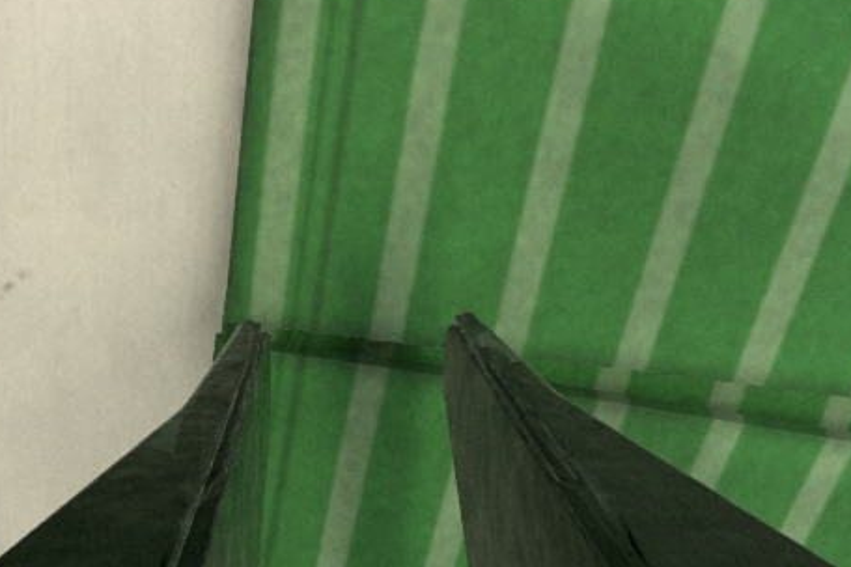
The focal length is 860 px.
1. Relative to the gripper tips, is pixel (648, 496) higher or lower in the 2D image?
Lower.
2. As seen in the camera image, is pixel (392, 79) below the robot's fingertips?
No.
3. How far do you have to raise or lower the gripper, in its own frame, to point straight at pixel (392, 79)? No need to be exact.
Up 4 centimeters.
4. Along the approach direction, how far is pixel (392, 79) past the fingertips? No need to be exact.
5 centimeters.
